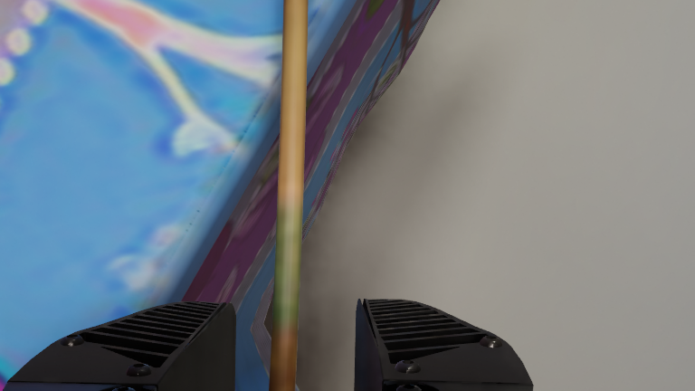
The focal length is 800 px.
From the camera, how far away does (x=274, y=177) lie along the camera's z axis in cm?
25.2

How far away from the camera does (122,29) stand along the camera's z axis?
20.3 cm

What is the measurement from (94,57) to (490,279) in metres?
0.736

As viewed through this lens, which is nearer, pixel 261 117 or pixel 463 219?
pixel 261 117

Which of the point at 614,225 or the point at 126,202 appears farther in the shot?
the point at 614,225

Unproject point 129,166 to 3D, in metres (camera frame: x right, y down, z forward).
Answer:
(-0.055, -0.007, 0.200)

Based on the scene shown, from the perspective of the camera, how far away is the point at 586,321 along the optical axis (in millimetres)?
888

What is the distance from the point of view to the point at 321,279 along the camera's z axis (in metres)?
0.890

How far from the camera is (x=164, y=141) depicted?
0.200m

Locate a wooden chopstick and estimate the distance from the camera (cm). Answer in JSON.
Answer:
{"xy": [283, 367], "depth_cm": 18.9}

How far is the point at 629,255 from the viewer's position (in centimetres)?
89.6

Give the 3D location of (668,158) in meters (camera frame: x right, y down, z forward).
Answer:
(0.366, -0.042, 0.909)

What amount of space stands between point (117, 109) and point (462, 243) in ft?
2.374

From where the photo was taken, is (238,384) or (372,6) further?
(238,384)

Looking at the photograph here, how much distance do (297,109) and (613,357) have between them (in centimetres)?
78.1

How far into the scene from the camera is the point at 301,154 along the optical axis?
19.4 cm

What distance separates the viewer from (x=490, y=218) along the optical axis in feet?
2.950

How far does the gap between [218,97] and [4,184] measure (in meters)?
0.058
